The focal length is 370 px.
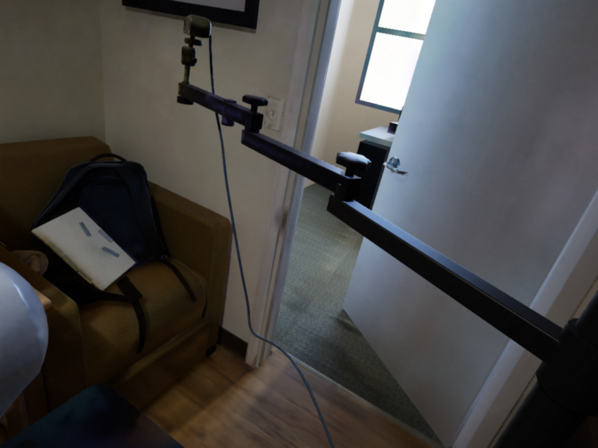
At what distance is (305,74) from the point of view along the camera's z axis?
114.8cm

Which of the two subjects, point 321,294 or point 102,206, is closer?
point 102,206

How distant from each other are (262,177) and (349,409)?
3.520ft

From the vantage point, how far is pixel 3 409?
216 mm

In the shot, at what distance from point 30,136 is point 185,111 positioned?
64.3 centimetres

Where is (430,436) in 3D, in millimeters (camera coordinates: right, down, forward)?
(555, 902, 1554)

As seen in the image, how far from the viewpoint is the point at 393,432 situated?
153.9cm

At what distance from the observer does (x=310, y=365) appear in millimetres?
1779

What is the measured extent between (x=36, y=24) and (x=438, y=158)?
1.626m

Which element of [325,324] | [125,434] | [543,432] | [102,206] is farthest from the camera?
[325,324]

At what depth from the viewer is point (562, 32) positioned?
107.9 centimetres

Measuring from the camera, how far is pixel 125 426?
548 millimetres

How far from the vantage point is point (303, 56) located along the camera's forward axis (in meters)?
1.134

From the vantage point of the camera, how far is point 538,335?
24.4 centimetres

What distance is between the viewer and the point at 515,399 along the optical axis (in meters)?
1.120

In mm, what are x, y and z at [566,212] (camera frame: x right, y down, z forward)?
(785, -35, 1077)

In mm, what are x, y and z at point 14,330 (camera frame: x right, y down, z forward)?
(-160, 60, 207)

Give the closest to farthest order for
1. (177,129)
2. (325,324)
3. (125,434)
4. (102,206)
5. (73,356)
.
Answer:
(125,434)
(73,356)
(102,206)
(177,129)
(325,324)

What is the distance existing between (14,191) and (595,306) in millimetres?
1585

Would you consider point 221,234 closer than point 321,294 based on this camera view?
Yes

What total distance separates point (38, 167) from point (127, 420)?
3.821 feet

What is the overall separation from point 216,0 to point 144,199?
0.756 meters

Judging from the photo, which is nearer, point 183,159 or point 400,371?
point 183,159
